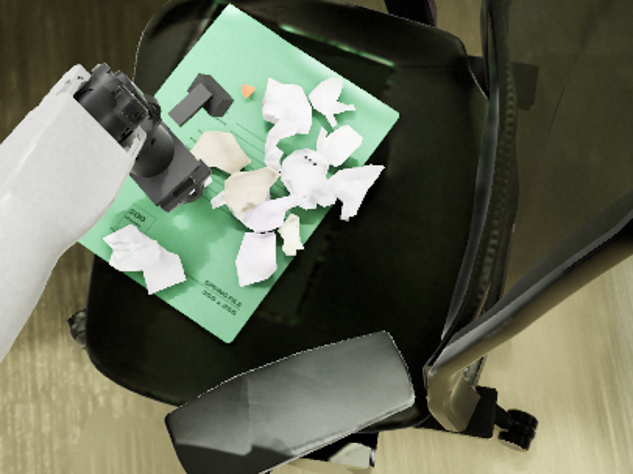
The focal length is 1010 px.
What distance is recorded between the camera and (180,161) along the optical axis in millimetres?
1073

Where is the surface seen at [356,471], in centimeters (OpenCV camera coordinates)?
(4.2, 24.8, 106.0)

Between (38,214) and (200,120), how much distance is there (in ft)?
1.360

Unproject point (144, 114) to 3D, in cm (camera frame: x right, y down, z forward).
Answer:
(-16.3, -11.6, 96.6)

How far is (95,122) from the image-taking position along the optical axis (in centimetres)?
91.5

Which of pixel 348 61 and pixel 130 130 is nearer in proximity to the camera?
pixel 130 130

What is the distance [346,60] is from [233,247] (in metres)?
0.280

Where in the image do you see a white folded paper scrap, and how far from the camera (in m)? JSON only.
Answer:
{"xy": [167, 275], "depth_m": 1.146}

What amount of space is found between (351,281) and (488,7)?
339mm

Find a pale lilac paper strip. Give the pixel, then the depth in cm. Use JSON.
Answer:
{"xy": [262, 220], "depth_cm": 116.1}

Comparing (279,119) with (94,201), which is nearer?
(94,201)

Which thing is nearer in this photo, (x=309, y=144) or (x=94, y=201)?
(x=94, y=201)

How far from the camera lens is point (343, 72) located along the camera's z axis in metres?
1.254

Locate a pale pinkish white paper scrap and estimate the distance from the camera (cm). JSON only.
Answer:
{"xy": [254, 253], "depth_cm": 115.2}

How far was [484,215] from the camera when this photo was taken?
1065 millimetres

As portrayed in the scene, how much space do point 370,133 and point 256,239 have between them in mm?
193

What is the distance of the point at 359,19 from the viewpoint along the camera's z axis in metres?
1.282

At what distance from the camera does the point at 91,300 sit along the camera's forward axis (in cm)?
116.7

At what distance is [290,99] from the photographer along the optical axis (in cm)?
121.2

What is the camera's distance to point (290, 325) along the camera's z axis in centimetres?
114.5
